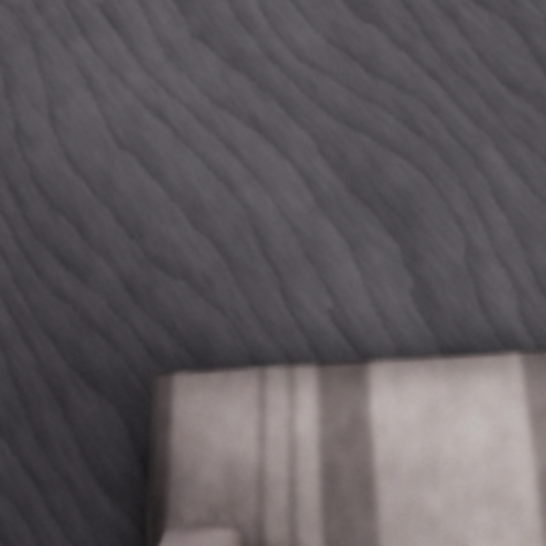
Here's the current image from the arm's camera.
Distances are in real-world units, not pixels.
- Distance (the point at [226, 244], the point at [10, 498]): 2 inches
- est. distance the point at [128, 520] to the point at [173, 136]: 2 inches
- sensor-to-point at [381, 387] distance: 5 inches
- measured distance the point at [381, 387] to the point at [192, 169]: 2 inches
- range to the point at [192, 169]: 6 inches
- camera proximity the point at [128, 520] vs the point at [173, 136]: the point at [128, 520]
